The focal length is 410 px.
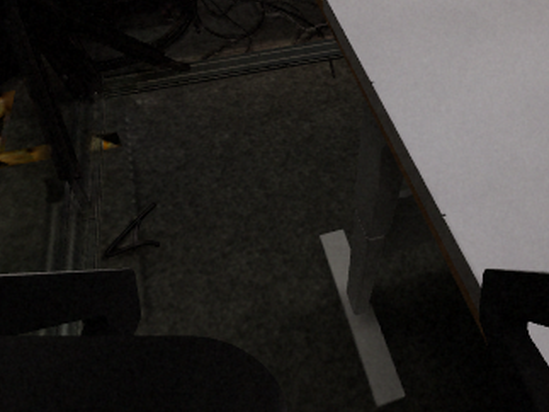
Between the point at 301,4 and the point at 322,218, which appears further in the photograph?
the point at 301,4

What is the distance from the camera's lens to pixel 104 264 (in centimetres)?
99.6

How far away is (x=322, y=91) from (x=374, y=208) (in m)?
0.841

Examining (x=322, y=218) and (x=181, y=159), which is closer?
(x=322, y=218)

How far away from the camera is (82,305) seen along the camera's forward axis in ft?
0.294

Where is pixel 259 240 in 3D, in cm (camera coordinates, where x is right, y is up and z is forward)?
(-3.2, -8.4, 98.3)

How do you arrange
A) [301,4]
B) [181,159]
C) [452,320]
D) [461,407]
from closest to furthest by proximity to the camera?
[461,407] → [452,320] → [181,159] → [301,4]

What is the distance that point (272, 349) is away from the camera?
83.9cm

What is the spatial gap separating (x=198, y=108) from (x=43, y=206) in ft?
1.547

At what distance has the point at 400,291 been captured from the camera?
2.854ft

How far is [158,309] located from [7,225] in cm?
45.3

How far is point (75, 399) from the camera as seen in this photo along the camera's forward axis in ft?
0.073

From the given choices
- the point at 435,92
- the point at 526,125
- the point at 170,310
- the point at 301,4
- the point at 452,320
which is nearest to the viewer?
the point at 526,125

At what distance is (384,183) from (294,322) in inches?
20.24

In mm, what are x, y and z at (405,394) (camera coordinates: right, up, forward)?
(257, -369, 756)

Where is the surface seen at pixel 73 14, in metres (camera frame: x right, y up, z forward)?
(-0.495, 0.480, 1.143)

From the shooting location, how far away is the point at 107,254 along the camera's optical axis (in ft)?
3.263

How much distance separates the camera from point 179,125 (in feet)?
3.998

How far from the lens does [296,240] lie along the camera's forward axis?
0.971 m

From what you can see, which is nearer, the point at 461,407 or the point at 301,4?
the point at 461,407

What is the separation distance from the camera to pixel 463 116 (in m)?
0.283

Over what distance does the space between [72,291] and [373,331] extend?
79.4cm

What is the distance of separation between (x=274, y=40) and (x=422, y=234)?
97.2 cm
